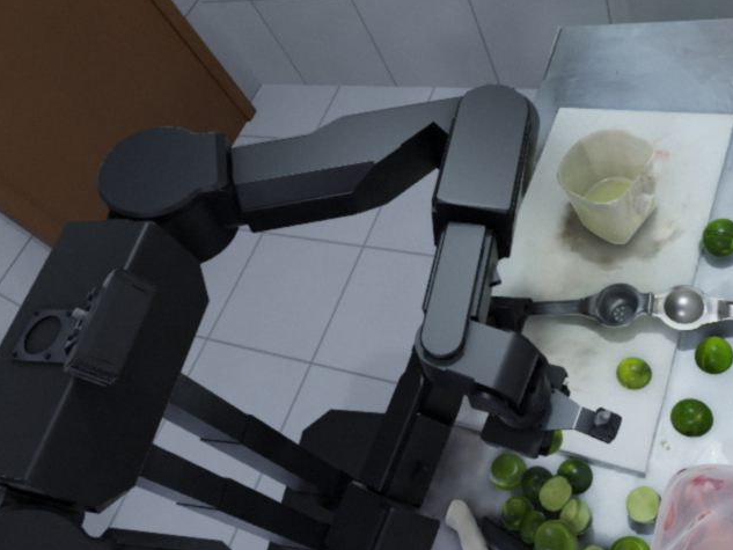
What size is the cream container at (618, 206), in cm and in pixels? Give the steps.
Physical span: about 14.3 cm
Opposite edges: (580, 218), (644, 138)
Span in the image = sqrt((644 - 580)^2 + (218 - 138)^2) = 102 px
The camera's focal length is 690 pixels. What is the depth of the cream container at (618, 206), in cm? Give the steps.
Distance = focal length * physical span / span in the image = 690 * 14.3 / 102 = 96.7 cm
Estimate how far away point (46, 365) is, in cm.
61.5
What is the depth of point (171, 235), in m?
0.717
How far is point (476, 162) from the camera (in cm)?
71.5
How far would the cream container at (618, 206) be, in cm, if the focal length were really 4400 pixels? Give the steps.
Distance = focal length * physical span / span in the image = 4400 * 14.3 / 102 = 616.9 cm
